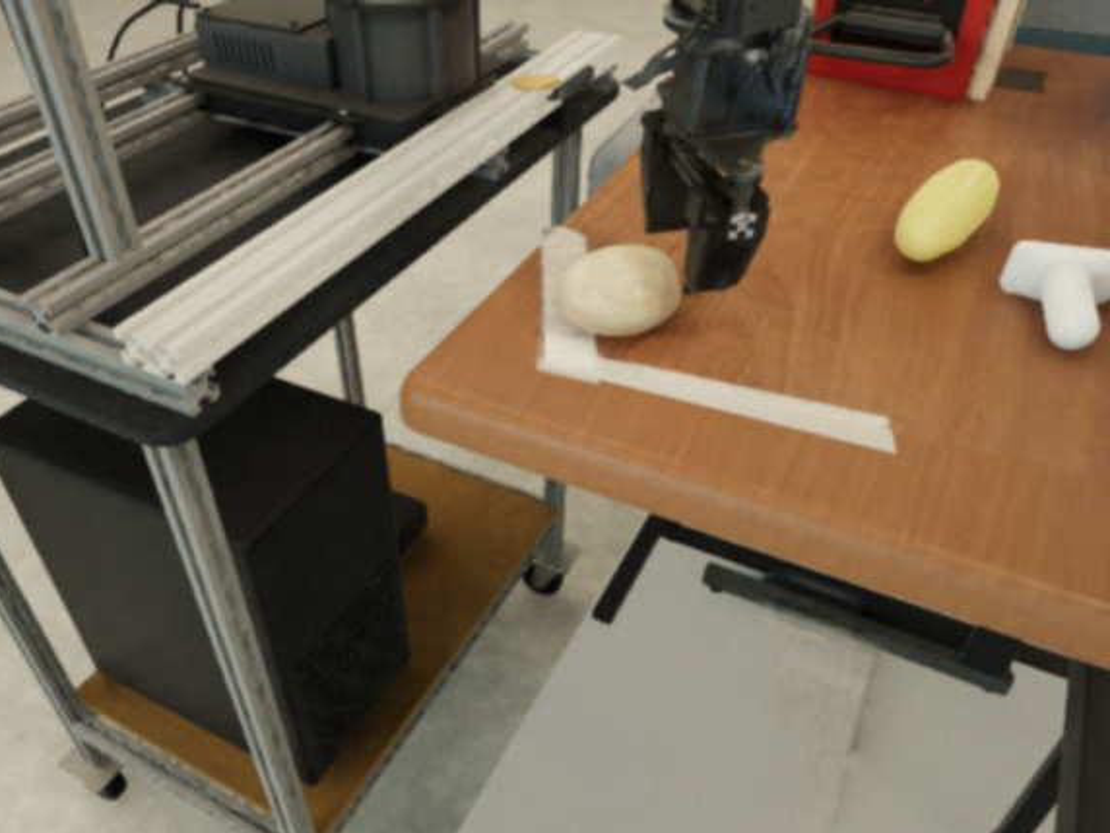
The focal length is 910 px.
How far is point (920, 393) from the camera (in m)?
0.382
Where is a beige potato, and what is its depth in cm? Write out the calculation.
Pixel: (631, 286)
Edges: (620, 244), (620, 335)
Span in pixels = 335 - 244 = 91 px
Physical span ≈ 4.3 cm
Distance from the camera = focal length · physical span / span in pixels = 910 · 4.3 / 91 = 43.0 cm
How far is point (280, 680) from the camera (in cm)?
67.8
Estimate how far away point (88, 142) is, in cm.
42.1
